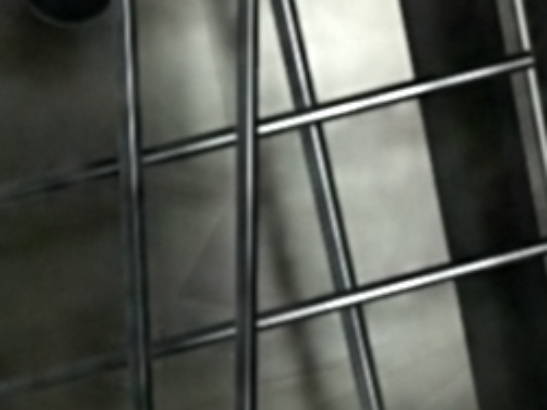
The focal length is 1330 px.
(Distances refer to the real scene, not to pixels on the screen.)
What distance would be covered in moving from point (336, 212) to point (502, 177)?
38 millimetres

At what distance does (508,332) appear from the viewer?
221 millimetres

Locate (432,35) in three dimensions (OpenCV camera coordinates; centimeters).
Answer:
(2.5, -2.7, 21.3)

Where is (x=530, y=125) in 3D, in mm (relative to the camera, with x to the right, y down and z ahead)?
(37, -11, 192)

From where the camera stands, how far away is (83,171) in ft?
0.592

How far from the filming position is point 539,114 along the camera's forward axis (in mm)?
191

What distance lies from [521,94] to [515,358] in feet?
0.169

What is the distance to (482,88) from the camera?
0.698 feet

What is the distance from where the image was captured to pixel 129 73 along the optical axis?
0.147 metres

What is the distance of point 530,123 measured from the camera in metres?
0.192

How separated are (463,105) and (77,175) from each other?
67 mm

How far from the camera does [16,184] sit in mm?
180

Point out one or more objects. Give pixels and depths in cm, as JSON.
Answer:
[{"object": "sink rack", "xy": [524, 20], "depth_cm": 18.9}]

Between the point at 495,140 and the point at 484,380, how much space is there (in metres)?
0.041

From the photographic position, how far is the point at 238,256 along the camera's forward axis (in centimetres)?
15.3
